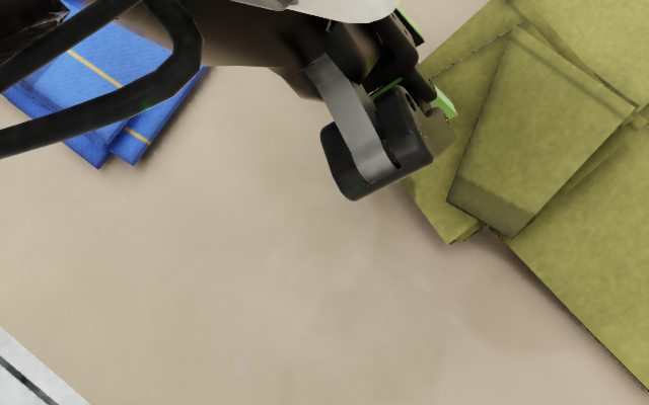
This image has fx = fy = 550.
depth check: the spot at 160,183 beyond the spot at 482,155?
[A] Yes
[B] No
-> A
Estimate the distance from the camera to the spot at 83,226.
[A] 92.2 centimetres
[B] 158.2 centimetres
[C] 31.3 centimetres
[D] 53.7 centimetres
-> C
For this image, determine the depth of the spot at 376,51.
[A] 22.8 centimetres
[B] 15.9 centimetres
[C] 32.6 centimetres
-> B
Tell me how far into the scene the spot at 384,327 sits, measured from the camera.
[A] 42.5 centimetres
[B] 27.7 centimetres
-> B
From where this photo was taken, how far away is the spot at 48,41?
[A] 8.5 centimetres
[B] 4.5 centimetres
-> A
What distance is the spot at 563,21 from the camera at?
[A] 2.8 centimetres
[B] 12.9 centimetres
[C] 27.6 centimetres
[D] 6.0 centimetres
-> C
